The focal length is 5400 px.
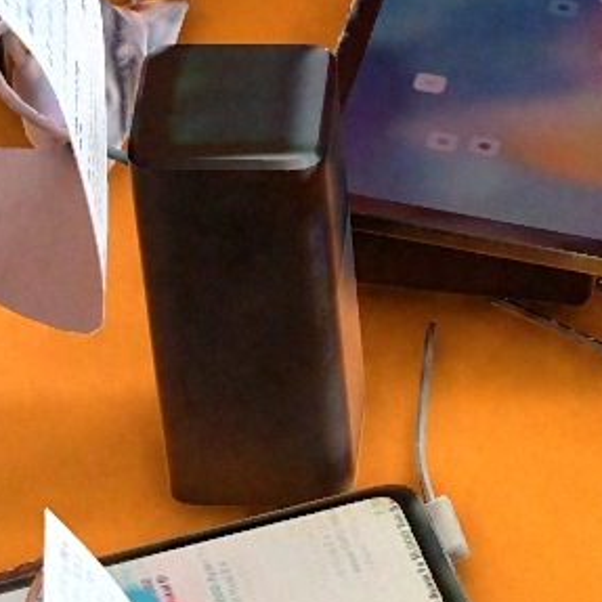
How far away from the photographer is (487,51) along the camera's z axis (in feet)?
5.34

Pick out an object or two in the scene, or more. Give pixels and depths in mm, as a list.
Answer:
- black power bank [248,349]: 1509 mm

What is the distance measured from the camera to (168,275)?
1493 mm

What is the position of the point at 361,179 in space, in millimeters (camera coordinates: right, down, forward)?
(18, -35, 1575)

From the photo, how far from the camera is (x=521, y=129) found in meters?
1.60

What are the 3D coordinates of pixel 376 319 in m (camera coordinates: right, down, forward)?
(0.022, 0.006, 1.607)

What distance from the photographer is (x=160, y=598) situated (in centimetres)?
151.1

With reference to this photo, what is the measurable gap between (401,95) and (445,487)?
0.13 m

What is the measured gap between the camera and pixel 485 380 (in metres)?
1.58

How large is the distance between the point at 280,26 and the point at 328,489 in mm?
221

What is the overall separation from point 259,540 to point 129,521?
45mm

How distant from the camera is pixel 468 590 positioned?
151.9 centimetres

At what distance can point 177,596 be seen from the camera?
1.51 meters

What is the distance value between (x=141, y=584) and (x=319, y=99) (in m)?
0.15

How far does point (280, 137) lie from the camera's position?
1.47 metres
